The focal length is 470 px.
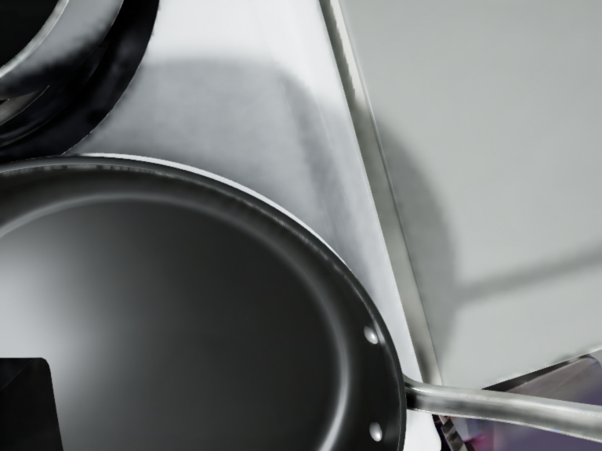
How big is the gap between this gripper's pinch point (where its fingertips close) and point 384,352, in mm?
153

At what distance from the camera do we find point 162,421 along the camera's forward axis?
0.27 meters

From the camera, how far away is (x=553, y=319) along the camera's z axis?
0.944ft

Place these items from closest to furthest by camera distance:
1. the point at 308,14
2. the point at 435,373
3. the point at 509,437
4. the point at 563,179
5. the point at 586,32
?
the point at 308,14 → the point at 586,32 → the point at 563,179 → the point at 435,373 → the point at 509,437

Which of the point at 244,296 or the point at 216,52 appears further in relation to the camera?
the point at 244,296

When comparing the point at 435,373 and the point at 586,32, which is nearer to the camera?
the point at 586,32

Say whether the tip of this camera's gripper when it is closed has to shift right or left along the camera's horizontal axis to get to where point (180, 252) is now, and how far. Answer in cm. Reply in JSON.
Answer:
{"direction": "left", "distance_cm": 6.8}

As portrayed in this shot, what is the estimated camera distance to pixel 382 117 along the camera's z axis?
0.787ft

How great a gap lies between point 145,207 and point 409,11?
15.9cm

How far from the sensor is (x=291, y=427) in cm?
27.7

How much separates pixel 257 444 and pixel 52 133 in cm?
20.5

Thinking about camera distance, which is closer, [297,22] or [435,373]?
[297,22]

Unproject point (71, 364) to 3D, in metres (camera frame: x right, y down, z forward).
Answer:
(-0.122, 0.074, 0.250)

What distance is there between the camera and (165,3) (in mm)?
217

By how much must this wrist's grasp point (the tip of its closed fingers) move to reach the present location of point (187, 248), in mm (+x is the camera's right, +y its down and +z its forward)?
(-65, -13, 154)

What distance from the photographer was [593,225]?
271 millimetres

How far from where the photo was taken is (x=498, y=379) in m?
0.30

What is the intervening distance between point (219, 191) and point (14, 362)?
16.1 centimetres

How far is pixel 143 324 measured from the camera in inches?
9.72

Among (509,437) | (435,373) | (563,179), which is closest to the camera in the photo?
(563,179)

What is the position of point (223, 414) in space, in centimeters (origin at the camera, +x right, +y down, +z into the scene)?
(-4.5, 10.8, 26.9)

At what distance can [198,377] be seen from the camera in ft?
0.85

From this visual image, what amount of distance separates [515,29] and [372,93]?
0.08m

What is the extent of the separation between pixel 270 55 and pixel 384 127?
68 mm

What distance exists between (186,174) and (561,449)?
57.5 cm

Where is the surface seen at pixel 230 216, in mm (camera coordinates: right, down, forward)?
(-35, -4, 234)

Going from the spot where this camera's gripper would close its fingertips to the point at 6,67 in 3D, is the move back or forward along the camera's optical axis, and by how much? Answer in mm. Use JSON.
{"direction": "forward", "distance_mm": 66}
